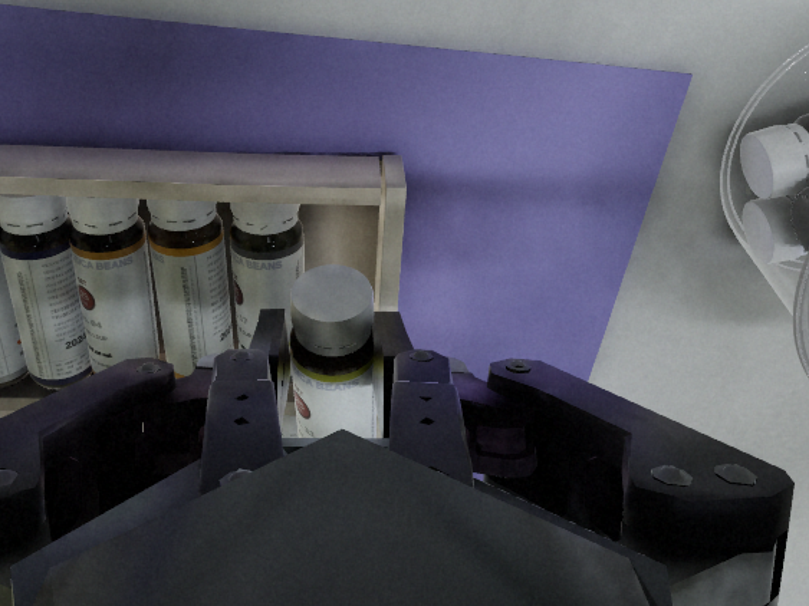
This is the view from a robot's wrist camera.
(1) How far is the fingertip position from the bottle at (112, 325)? Measure in cm. Format: JSON
Solution: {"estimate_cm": 8.5}
